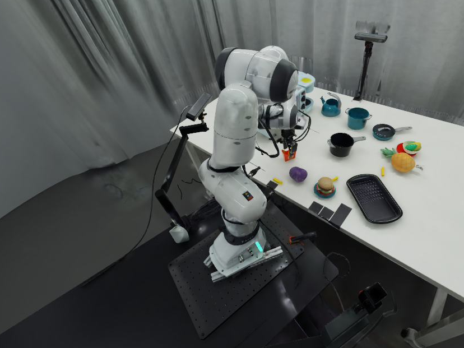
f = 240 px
Query: What's the teal pot @ (361, 116)'s width, in feet? Number only.
Result: 0.4
Query: Find which of the saucepan @ (338, 140) and the teal kettle lies farther from the camera.
Result: teal kettle
Query: Which is closer to the camera if you compare the teal pot @ (361, 116) and the orange pineapple @ (402, 163)?
Result: orange pineapple
